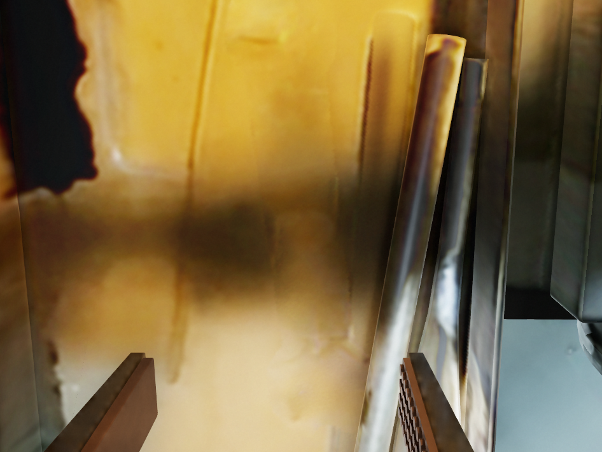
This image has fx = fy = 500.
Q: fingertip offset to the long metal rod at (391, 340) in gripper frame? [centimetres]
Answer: 3.8 centimetres to the right, 0.1 centimetres up and 1.3 centimetres forward
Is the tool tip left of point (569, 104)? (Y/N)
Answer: Y
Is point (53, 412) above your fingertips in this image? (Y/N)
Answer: N
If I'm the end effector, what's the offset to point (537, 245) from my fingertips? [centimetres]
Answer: 11.7 centimetres to the right, 1.5 centimetres up and 7.8 centimetres forward
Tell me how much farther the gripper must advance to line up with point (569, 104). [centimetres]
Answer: About 6.4 centimetres
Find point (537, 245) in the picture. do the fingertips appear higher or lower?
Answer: Lower
